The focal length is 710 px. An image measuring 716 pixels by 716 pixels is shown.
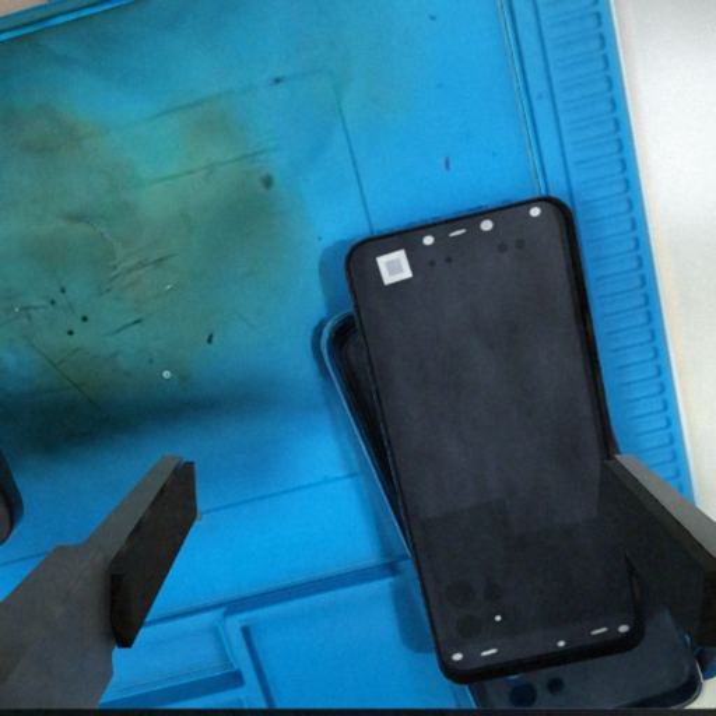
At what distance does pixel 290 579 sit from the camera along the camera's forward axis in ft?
0.896

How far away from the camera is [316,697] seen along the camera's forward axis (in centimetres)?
28.5

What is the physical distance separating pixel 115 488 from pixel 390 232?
5.53 inches

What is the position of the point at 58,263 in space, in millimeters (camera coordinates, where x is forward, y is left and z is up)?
(246, 104, 33)

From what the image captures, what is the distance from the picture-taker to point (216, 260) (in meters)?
0.246

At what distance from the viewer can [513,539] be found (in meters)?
0.252

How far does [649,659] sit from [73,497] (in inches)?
8.98

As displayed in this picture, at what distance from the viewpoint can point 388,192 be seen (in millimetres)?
240

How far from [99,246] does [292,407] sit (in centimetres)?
8.8

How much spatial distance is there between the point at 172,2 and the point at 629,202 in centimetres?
16.4

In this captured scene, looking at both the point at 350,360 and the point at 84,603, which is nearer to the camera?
the point at 84,603

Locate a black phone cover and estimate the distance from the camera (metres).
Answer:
(453, 410), 0.243 metres

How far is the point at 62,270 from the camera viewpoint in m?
0.246

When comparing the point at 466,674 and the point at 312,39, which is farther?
the point at 466,674

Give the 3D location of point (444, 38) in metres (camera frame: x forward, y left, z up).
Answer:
(0.230, -0.028, 0.104)

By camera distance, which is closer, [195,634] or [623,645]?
[623,645]

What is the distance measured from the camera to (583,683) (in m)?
0.274

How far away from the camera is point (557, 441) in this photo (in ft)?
0.804
